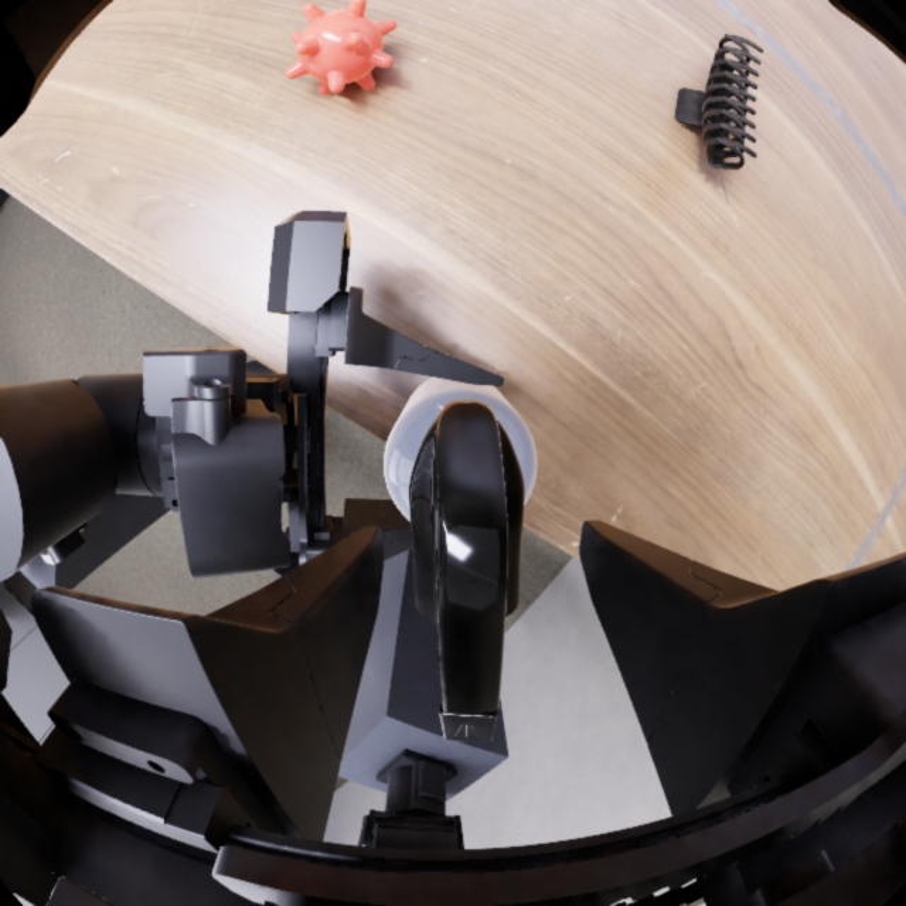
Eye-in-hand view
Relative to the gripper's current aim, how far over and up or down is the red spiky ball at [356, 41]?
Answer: left 56 millimeters; up 214 millimeters
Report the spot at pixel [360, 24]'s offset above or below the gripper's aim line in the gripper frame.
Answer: up 233 millimeters
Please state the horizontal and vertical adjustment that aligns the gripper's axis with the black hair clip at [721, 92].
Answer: right 181 millimeters; up 239 millimeters
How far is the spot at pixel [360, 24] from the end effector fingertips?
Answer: 267 millimeters
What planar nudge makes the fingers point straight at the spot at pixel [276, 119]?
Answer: left 119 millimeters; up 198 millimeters
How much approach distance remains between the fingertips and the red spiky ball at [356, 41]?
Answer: 110 millimeters
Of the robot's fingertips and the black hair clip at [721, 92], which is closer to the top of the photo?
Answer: the black hair clip at [721, 92]
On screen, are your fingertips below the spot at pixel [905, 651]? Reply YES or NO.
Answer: NO
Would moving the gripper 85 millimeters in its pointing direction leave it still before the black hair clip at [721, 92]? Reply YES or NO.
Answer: YES
